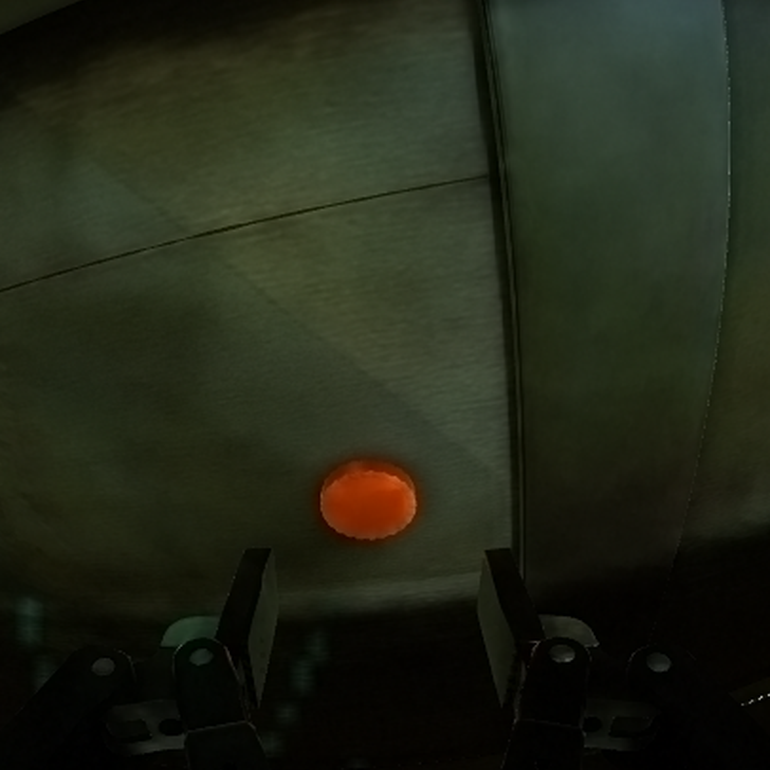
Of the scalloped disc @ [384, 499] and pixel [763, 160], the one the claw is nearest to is the scalloped disc @ [384, 499].
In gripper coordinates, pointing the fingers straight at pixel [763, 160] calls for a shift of 11.6 cm to the right and 11.3 cm up.
